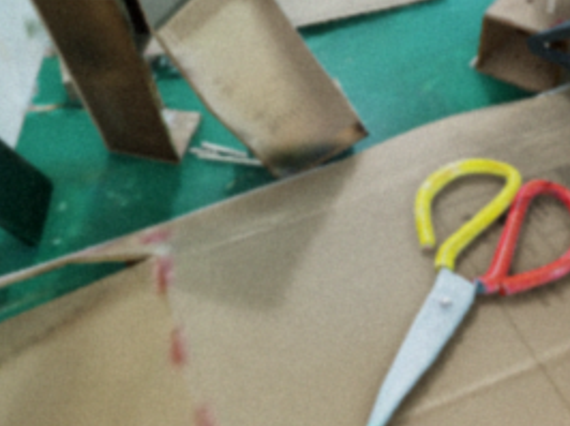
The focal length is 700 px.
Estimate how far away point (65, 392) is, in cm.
48.7
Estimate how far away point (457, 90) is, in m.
0.67
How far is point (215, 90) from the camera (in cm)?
53.8
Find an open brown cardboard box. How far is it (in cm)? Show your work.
Pixel: (236, 22)
Edge pixels: (186, 79), (289, 19)
Span in pixels = sqrt((289 - 186)^2 + (79 - 19)^2) = 119 px
Real span ≈ 8.9 cm
Distance from the camera = focal length * real span / span in pixels = 700 * 8.9 / 119 = 52.4 cm
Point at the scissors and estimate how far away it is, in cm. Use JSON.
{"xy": [451, 287], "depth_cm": 46.2}
